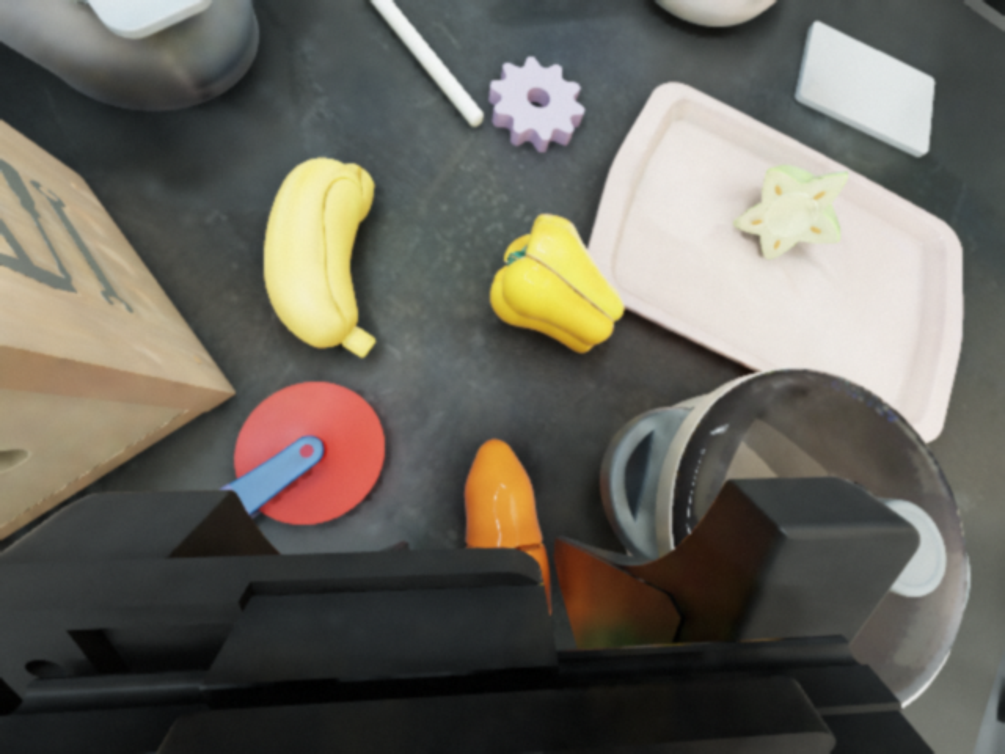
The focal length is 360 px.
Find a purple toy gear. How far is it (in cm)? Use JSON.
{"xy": [506, 113], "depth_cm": 19.7}
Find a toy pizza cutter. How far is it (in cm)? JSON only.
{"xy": [321, 476], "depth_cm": 15.2}
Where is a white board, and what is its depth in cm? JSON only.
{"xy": [853, 66], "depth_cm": 25.1}
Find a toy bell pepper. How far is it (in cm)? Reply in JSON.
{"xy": [529, 302], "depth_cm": 14.4}
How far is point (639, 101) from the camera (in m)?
0.224
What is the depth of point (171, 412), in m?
0.141
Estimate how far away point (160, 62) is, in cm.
15.5
